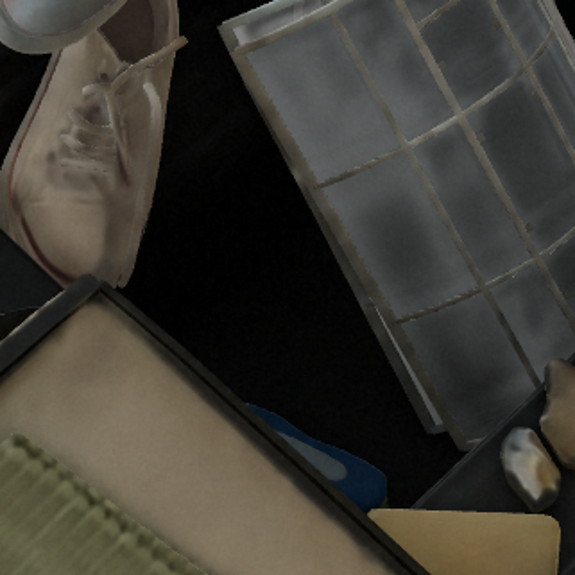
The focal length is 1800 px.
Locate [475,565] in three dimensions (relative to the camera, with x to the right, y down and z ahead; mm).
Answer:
(83, 123, 818)

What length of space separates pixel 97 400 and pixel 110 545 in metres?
0.060

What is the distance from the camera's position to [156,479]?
2.212 feet

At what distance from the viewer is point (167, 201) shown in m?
1.050

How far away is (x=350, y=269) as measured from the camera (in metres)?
1.114

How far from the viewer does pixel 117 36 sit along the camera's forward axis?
40.98 inches

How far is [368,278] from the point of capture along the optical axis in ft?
3.641

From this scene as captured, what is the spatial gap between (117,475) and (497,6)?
1.640 ft

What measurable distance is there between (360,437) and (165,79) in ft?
0.941

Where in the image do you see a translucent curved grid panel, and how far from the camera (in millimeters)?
(448,210), 1081 millimeters

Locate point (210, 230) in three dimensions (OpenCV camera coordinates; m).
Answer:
(-0.048, -0.035, 1.115)

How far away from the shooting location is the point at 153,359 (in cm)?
69.9

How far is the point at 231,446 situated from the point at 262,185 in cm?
46.5

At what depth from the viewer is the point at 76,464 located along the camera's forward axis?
26.55 inches

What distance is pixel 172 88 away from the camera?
1.060 metres
